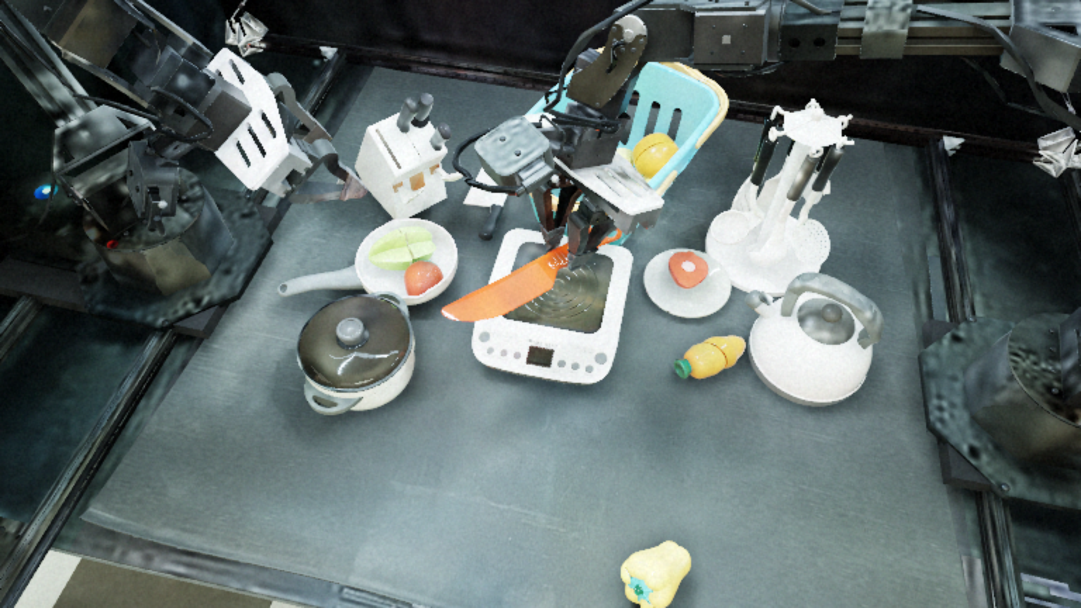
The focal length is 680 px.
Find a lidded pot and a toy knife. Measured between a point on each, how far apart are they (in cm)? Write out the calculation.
Lidded pot: pixel (363, 355), depth ≈ 66.5 cm
Toy knife: pixel (515, 296), depth ≈ 63.6 cm
Difference in the image plane ≈ 16.1 cm
Depth difference = 66.5 − 63.6 = 2.9 cm
Straight-line distance = √(difference in the image plane² + depth difference²) = √(16.1² + 2.9²) = 16.4 cm
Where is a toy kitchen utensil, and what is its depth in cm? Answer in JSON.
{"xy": [822, 178], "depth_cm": 69.9}
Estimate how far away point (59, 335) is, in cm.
75.6
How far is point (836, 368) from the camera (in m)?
0.68
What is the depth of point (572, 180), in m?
0.59
